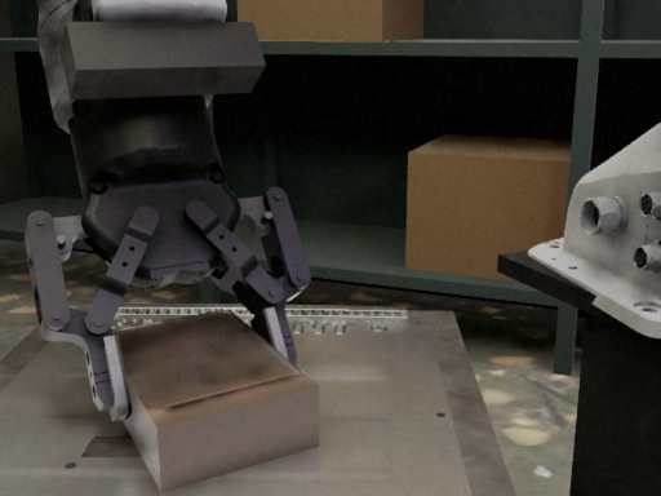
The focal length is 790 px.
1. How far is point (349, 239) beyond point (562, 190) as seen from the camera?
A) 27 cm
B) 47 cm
B
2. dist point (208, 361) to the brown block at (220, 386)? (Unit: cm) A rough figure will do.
3 cm.
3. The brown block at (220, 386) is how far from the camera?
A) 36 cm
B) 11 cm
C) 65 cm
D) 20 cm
A
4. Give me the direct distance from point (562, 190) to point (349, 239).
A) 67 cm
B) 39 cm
A
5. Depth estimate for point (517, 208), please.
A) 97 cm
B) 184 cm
B
